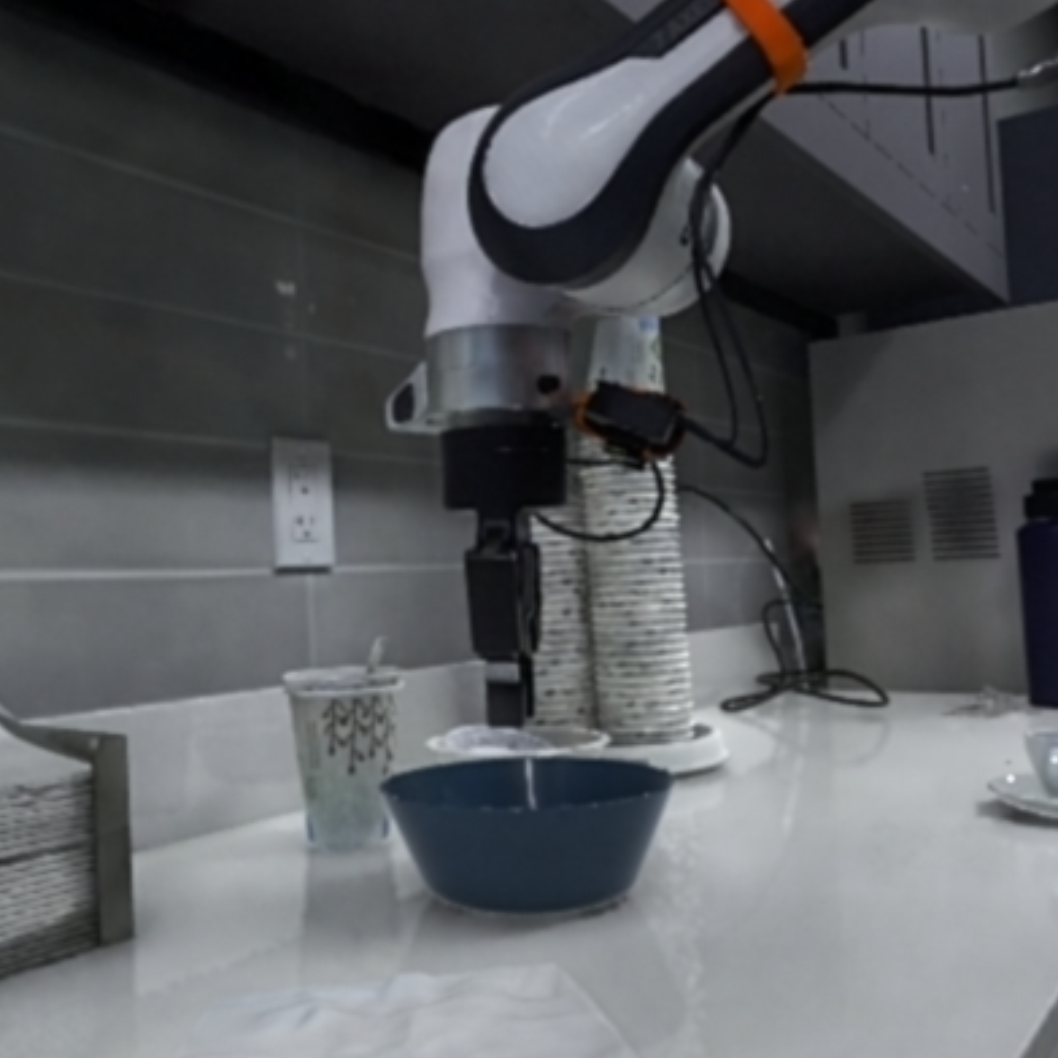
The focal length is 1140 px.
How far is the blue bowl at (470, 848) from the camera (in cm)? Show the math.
Real size ≈ 14.4 cm
Edge pixels: (400, 835), (655, 835)
Size in the image = 655 - 400 = 255 px
Depth = focal length · real size / size in the image = 1140 · 14.4 / 255 = 64.4 cm
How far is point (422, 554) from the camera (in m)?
1.139
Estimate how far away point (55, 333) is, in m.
0.824
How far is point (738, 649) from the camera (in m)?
1.669
